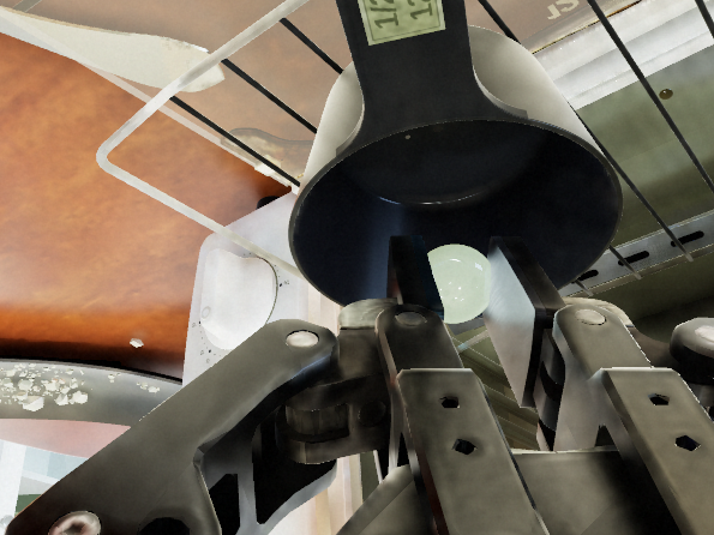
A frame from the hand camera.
Identify the one closer to the camera: the spot at pixel 403,319 or the spot at pixel 59,517. Answer in a sentence. Comparing the spot at pixel 403,319 and the spot at pixel 59,517, the smaller distance from the camera belongs to the spot at pixel 59,517.
Which is farther away in this picture, the spot at pixel 229,340 or the spot at pixel 653,56? Answer in a sentence. Ranking the spot at pixel 229,340 and the spot at pixel 653,56 by depth, the farther comes out as the spot at pixel 229,340.
Which one's further back, the spot at pixel 694,252 or the spot at pixel 315,269? Answer in a sentence. From the camera's viewpoint, the farther of the spot at pixel 694,252 and the spot at pixel 315,269 is the spot at pixel 694,252.
is the camera less than 2 inches away from the spot at pixel 328,400
Reply YES or NO. NO.
Distance, the spot at pixel 328,400 to the spot at pixel 229,340? Answer in a sentence. The distance of the spot at pixel 328,400 from the spot at pixel 229,340 is about 7.1 inches.
